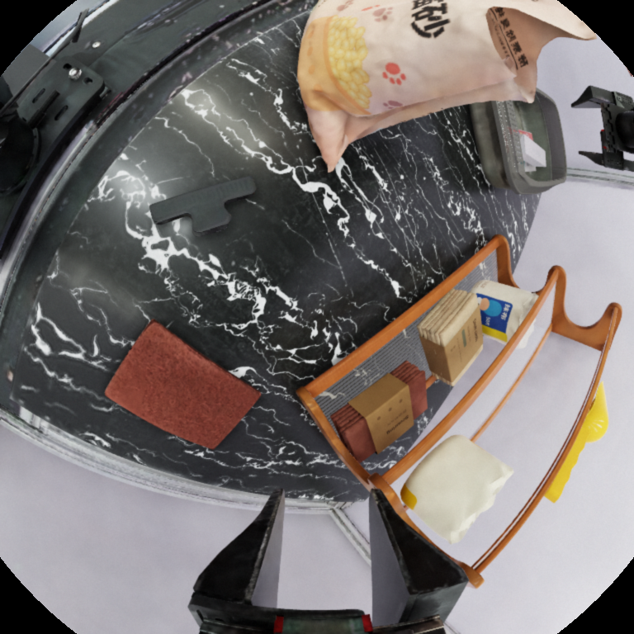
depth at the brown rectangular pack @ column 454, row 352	382 mm.
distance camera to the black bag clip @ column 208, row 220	217 mm.
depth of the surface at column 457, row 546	370 mm.
